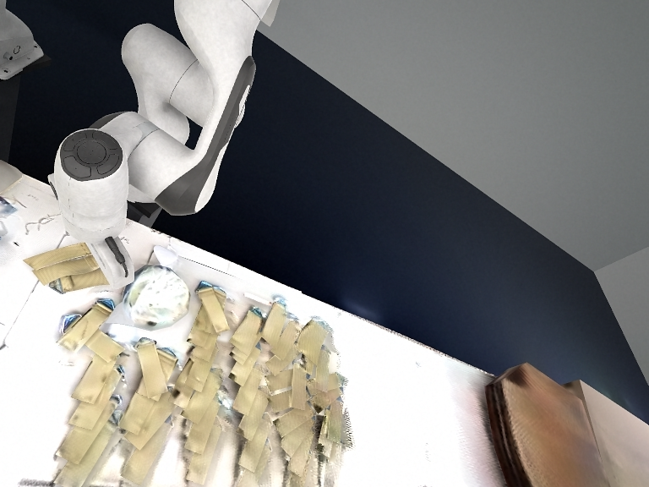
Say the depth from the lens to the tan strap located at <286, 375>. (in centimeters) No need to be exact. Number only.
101
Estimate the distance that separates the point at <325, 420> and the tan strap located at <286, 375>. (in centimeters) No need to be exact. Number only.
15
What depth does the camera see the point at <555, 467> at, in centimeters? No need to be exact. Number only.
134
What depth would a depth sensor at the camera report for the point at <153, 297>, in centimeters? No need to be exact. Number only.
85
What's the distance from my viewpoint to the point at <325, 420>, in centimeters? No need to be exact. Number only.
101
